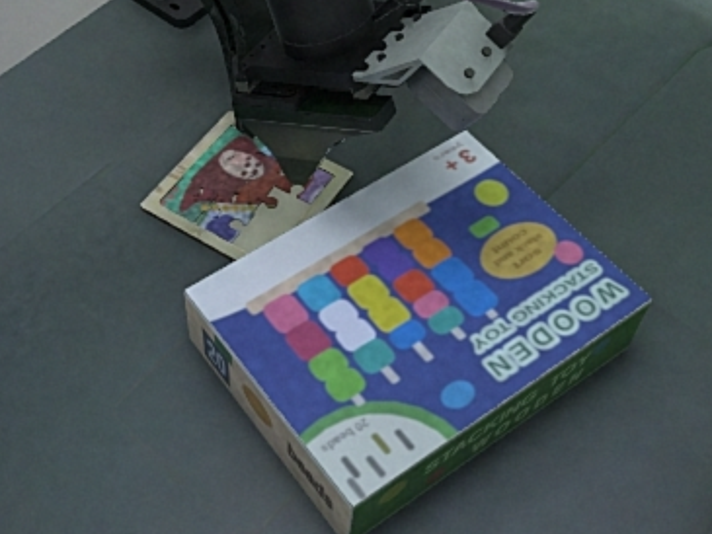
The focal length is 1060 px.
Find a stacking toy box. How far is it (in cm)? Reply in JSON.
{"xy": [354, 295], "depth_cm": 63.1}
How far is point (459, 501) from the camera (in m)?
0.612
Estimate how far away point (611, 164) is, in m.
0.765
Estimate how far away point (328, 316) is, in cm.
62.2
